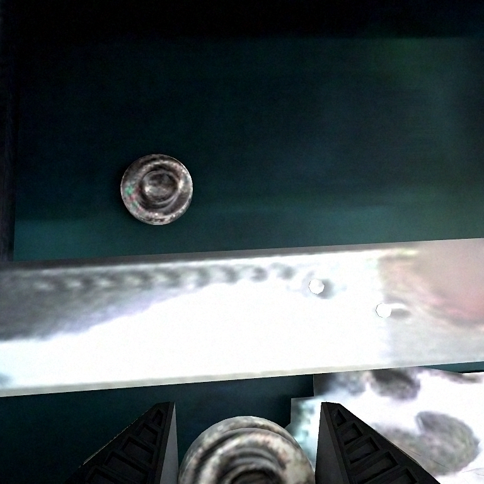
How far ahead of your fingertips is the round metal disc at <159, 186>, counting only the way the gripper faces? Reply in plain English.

In the gripper's forward direction, the gap from the tips to the round metal disc at <159, 186> measures 134 mm.

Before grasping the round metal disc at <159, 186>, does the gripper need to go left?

Yes

